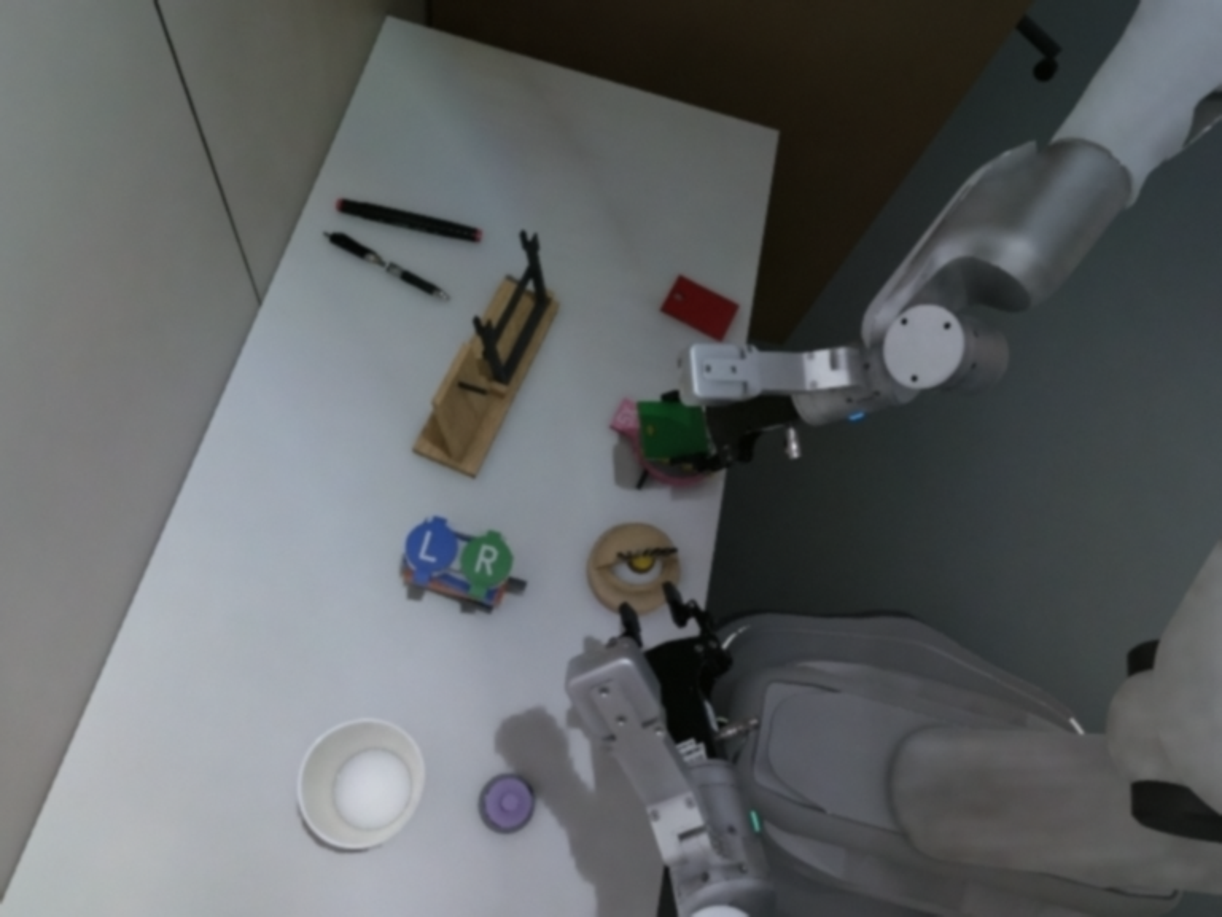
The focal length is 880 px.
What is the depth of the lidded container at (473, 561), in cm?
74.1
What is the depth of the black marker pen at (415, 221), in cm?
92.0
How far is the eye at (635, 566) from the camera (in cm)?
82.4
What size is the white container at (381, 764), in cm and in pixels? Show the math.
Real span ≈ 8.8 cm
Opposite edges: (361, 719), (361, 848)
Apparent span = 848 − 719 = 129 px
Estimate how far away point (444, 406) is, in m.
0.762
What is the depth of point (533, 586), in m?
0.825
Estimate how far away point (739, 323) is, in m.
0.983
